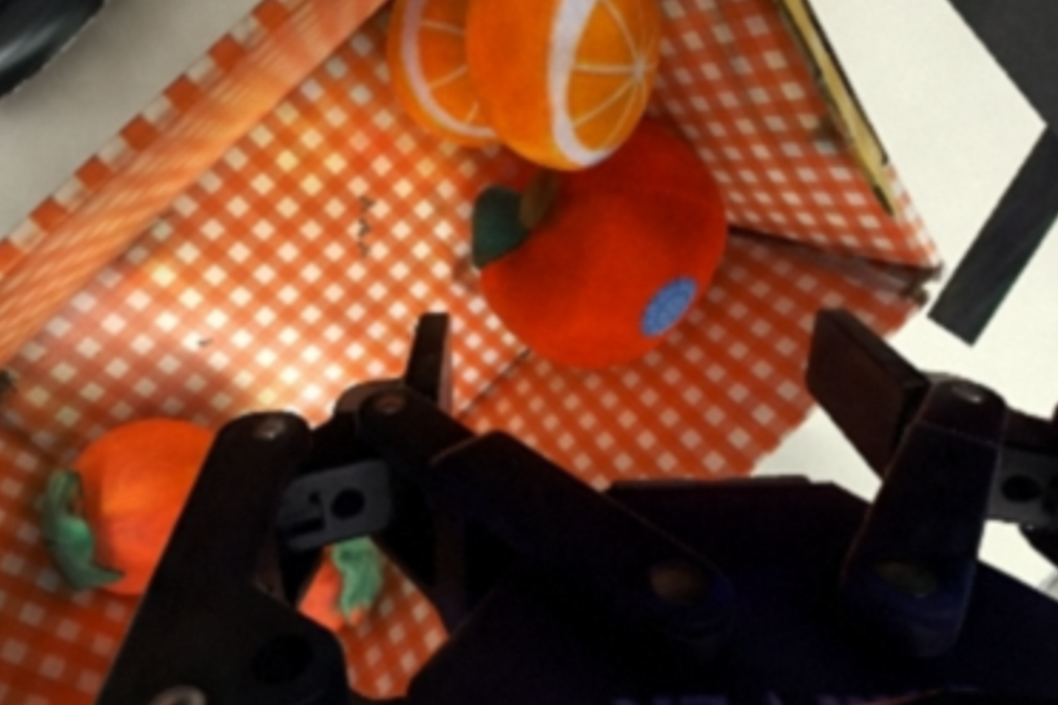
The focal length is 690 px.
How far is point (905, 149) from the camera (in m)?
0.32
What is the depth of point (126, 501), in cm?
18.8
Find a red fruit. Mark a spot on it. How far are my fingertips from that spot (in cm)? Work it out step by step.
Where the fingertips would meet: pixel (625, 323), depth ≈ 17.5 cm
Red fruit: pixel (661, 240), depth ≈ 18.8 cm
Forward = object depth - fingertip depth = 18.8 - 17.5 = 1.3 cm
Right of the fingertips ≈ 1.2 cm
Down from the fingertips ≈ -2.2 cm
Distance = √(forward² + right² + down²) = √(1.3² + 1.2² + (-2.2)²) = 2.8 cm
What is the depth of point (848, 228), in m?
0.22
